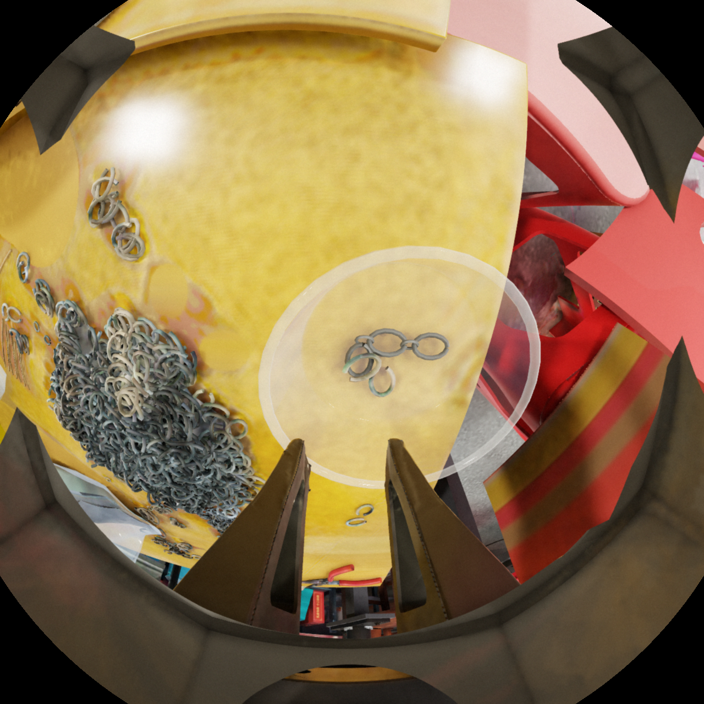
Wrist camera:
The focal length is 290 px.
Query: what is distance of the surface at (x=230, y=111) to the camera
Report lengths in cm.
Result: 8.5 cm
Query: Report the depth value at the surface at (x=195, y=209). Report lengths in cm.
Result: 10.6 cm
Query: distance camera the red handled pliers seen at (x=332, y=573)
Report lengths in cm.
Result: 29.0 cm
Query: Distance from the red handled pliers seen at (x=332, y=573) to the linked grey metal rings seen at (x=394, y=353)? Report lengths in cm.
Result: 32.4 cm
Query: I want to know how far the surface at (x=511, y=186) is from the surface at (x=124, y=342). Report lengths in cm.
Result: 21.8 cm
